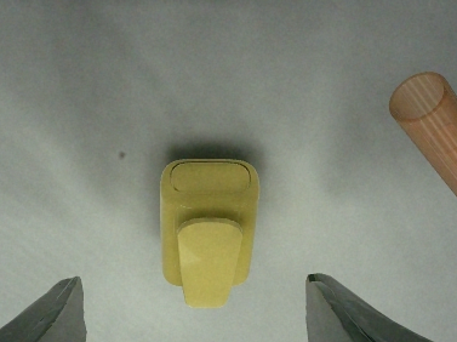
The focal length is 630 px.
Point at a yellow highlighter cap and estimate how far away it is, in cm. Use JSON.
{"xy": [200, 227], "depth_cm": 14.2}
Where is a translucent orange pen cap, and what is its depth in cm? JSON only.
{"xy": [446, 120], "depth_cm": 12.4}
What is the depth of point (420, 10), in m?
0.12
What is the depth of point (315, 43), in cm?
12.3
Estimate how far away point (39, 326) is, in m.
0.11
